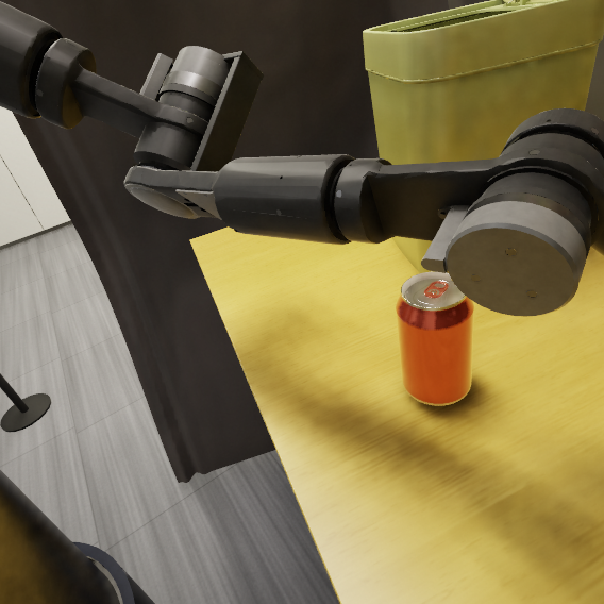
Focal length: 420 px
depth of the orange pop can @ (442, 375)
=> about 36.5 centimeters
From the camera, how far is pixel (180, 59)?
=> about 39.2 centimeters
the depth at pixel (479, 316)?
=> about 48.4 centimeters
